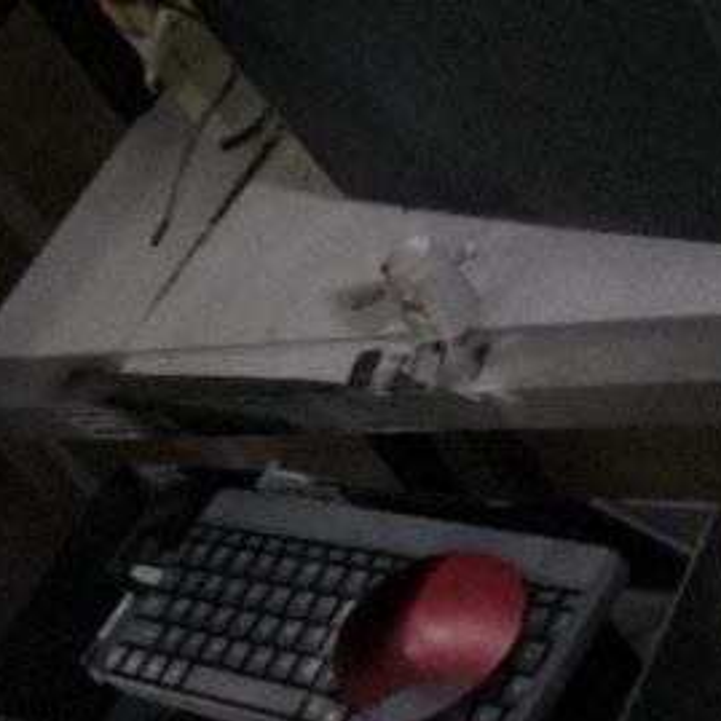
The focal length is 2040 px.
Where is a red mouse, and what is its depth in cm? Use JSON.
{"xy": [381, 666], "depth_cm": 93.0}
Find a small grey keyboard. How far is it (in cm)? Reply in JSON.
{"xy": [250, 553], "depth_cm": 107.5}
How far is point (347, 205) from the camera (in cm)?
117.8
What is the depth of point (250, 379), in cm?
112.1
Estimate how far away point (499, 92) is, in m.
0.97
